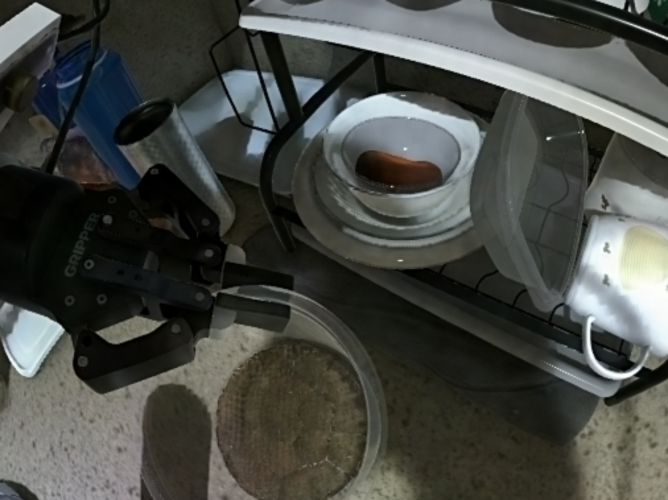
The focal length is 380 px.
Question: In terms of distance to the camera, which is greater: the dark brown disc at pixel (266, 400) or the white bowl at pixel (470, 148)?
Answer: The white bowl.

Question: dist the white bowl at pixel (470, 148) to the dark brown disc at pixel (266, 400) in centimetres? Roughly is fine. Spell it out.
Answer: Twenty-seven centimetres.

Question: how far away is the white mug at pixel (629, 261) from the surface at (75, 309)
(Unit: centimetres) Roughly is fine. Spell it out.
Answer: Thirty-four centimetres.

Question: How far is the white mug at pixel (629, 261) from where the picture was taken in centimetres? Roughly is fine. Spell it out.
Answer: Twenty-two centimetres.

